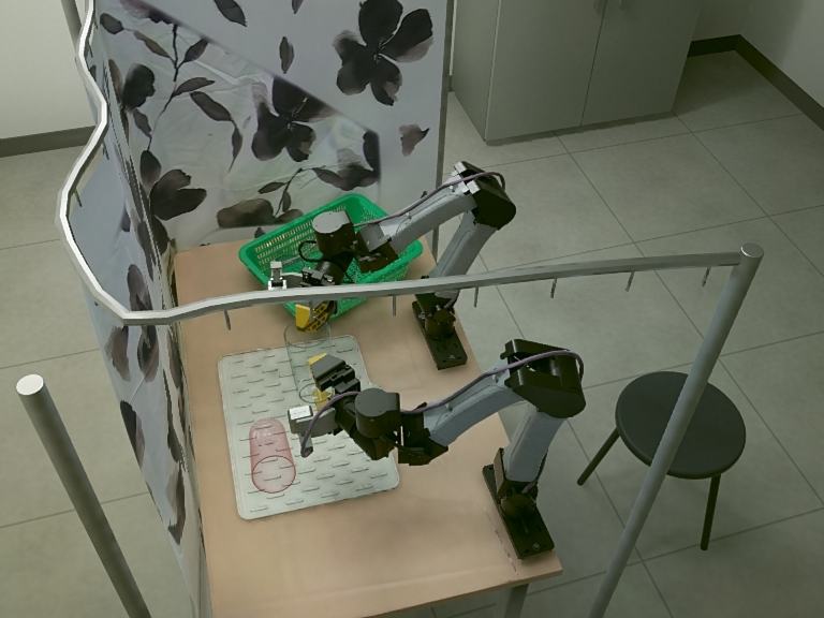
is the transparent pink cup near (275, 453) thinner than 0.15m across
yes
